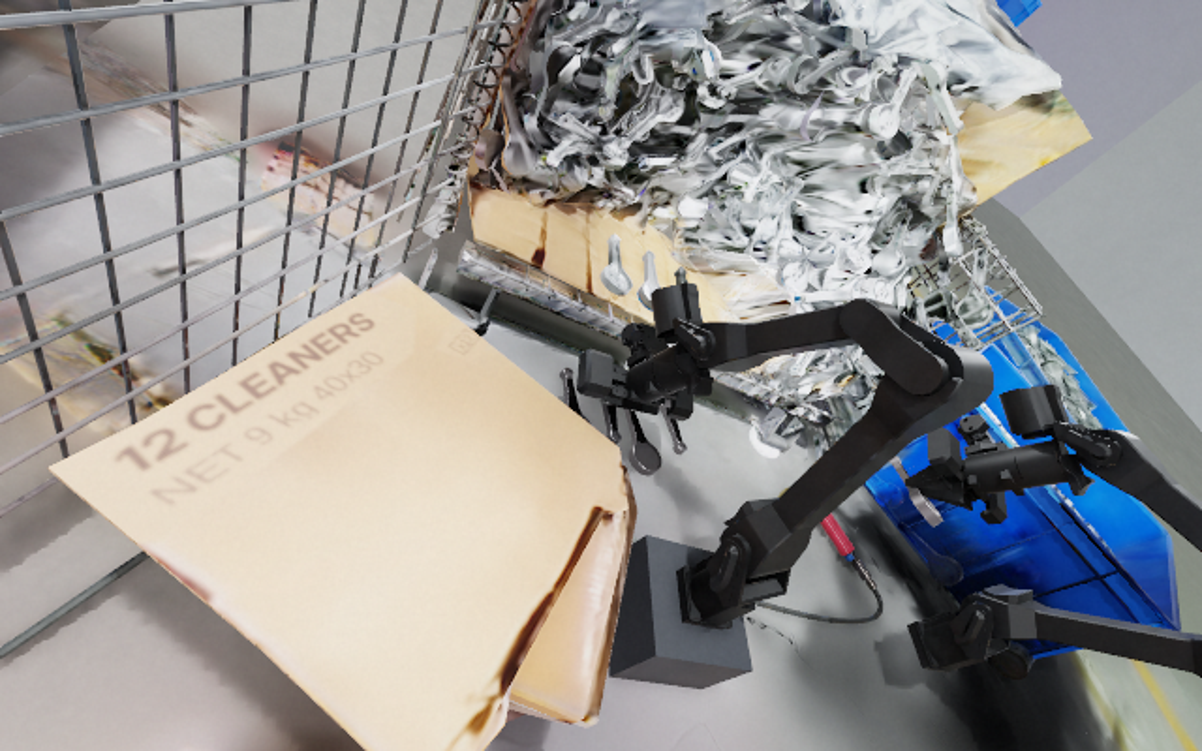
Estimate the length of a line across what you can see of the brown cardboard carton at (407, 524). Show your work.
True size ≈ 38.3 cm
Edge pixels: (231, 368), (602, 696)
Size in the image = √((602 − 231)² + (696 − 368)²) = 495 px
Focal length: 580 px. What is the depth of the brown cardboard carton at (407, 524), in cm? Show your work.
Distance = focal length × true size ÷ size in the image = 580 × 38.3 ÷ 495 = 44.9 cm
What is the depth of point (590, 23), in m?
0.85
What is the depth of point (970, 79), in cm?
102.0
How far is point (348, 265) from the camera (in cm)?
63.3
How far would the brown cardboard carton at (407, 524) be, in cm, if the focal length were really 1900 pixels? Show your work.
Distance = focal length × true size ÷ size in the image = 1900 × 38.3 ÷ 495 = 147.0 cm
